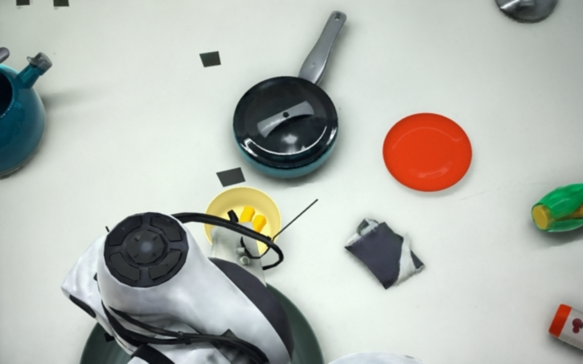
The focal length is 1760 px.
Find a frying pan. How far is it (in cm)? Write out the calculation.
Location: (265, 123)
Edges: (233, 121), (338, 121)
Span in pixels = 338 - 233 = 105 px
Real span: about 11.3 cm
Distance from the camera = focal length * real span / span in pixels = 1760 * 11.3 / 105 = 189.4 cm
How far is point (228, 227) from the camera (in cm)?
157.0
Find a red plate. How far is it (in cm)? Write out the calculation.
Location: (426, 158)
Edges: (382, 152), (471, 152)
Span in pixels = 471 - 382 = 89 px
Real span: about 9.7 cm
Distance from the camera = focal length * real span / span in pixels = 1760 * 9.7 / 89 = 191.8 cm
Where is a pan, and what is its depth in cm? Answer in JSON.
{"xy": [330, 34], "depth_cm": 194.9}
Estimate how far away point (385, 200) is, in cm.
189.3
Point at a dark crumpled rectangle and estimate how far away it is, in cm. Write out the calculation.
Location: (385, 252)
Edges: (360, 224), (410, 274)
Span in pixels = sqrt((410 - 360)^2 + (274 - 224)^2) = 71 px
Real span: about 7.6 cm
Distance from the camera = focal length * real span / span in pixels = 1760 * 7.6 / 71 = 188.4 cm
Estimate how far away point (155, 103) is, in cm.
193.8
